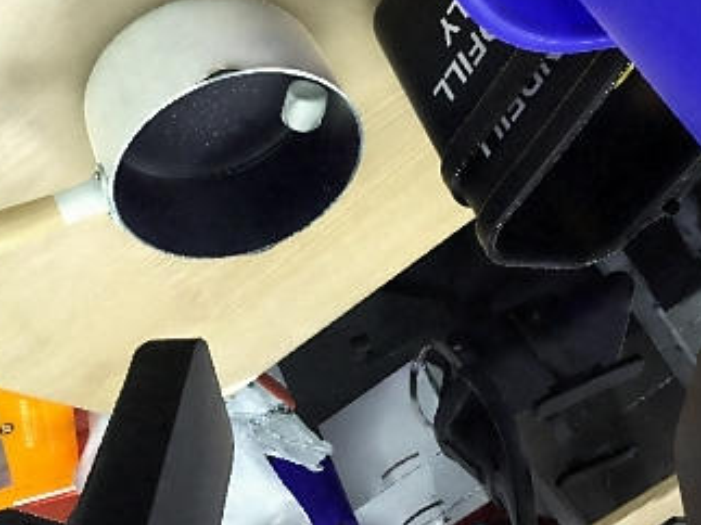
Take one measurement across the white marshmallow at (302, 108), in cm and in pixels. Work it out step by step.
Real size ≈ 3.4 cm
Edges: (297, 129), (311, 82)
Size in pixels = √((311 - 297)² + (129 - 82)²) = 49 px
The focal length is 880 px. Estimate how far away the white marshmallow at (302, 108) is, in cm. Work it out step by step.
Distance from the camera = focal length · real size / size in pixels = 880 · 3.4 / 49 = 61.1 cm
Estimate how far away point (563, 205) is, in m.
0.594
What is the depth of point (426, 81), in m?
0.542
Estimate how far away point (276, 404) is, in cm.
119.8
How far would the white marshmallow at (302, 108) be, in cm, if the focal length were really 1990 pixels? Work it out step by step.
Distance from the camera = focal length · real size / size in pixels = 1990 · 3.4 / 49 = 138.1 cm
